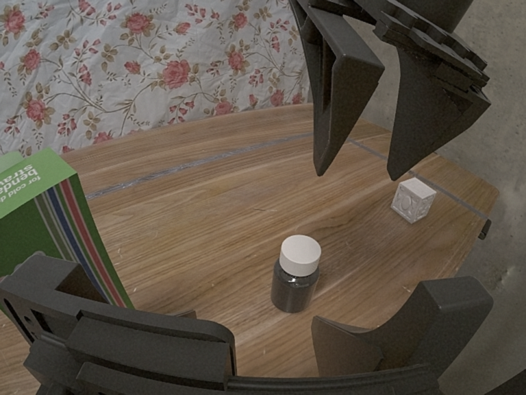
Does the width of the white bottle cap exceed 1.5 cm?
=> yep
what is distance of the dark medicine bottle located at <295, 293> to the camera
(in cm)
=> Approximately 24.4 cm.
